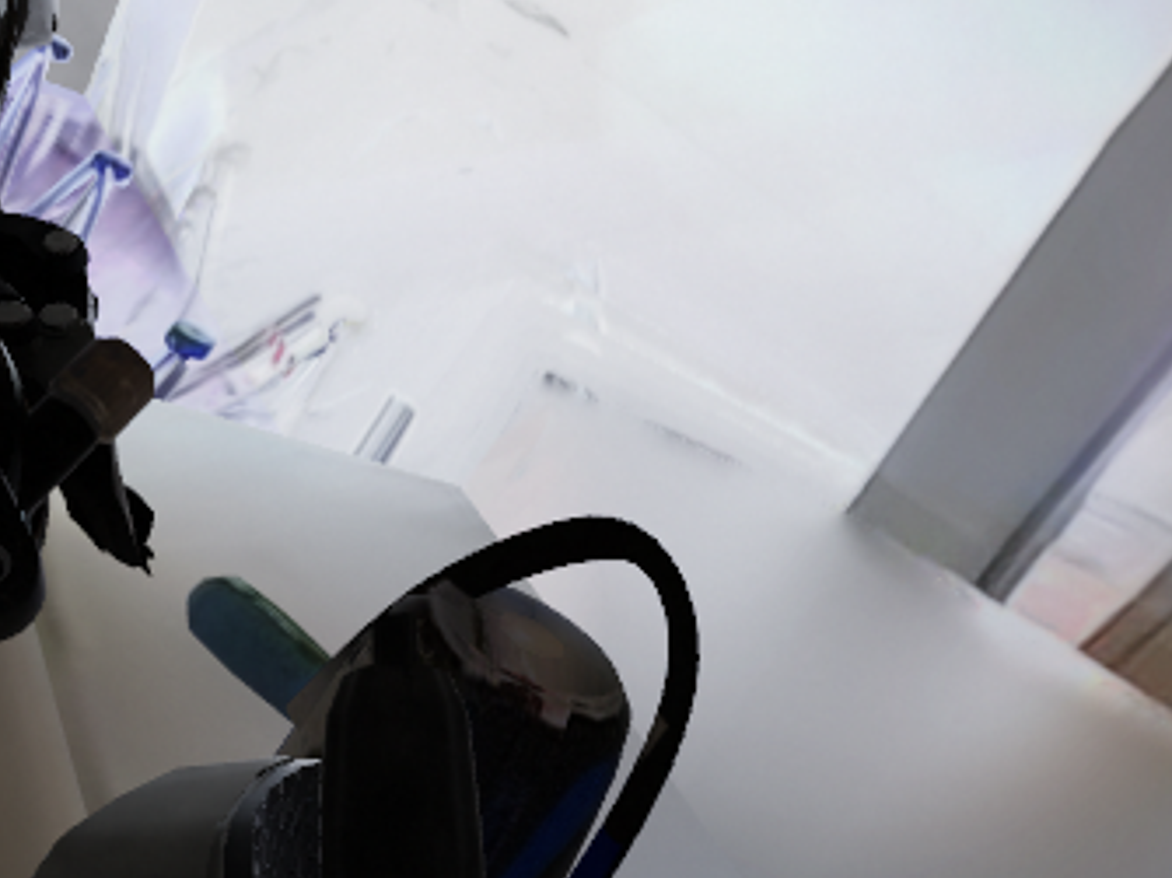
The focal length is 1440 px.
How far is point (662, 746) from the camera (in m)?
0.37
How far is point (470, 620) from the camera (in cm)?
38.0
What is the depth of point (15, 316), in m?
0.29
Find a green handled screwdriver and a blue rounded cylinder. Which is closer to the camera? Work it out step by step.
Green handled screwdriver: at (225, 613), depth ≈ 53.5 cm
Blue rounded cylinder: at (509, 669), depth ≈ 36.7 cm
Depths: 36.7 < 53.5
Answer: blue rounded cylinder
